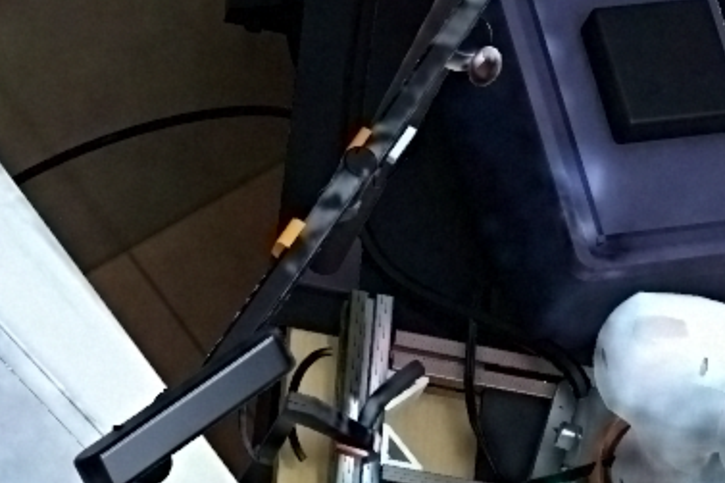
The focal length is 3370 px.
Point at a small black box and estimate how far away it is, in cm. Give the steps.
Pixel: (643, 93)
Edges: (641, 2), (682, 137)
Span in pixels = √((682 − 641)² + (137 − 2)²) = 141 px
Real span ≈ 12.0 cm
Distance = focal length × real span / span in pixels = 3370 × 12.0 / 141 = 286.8 cm
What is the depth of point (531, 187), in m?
2.852
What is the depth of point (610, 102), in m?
2.819
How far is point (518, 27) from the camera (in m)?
2.851
